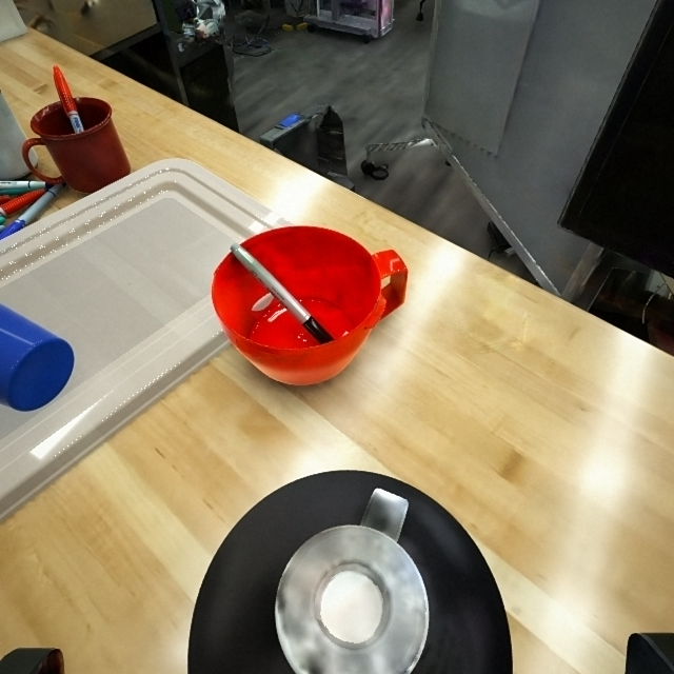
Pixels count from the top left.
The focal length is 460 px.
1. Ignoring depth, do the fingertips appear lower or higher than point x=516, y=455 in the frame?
In the frame, the fingertips appear lower than point x=516, y=455.
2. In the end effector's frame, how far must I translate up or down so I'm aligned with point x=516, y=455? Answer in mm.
It's 78 millimeters down.
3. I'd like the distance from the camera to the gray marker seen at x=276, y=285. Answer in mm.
That's 389 millimeters.
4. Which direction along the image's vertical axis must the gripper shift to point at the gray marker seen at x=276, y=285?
Up from the camera's view.
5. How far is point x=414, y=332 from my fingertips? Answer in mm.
Distance is 366 millimeters.
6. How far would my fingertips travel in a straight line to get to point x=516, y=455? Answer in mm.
Looks like 316 millimeters.
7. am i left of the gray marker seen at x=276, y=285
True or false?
False.
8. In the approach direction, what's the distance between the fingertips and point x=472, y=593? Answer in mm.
Close to 12 millimeters.
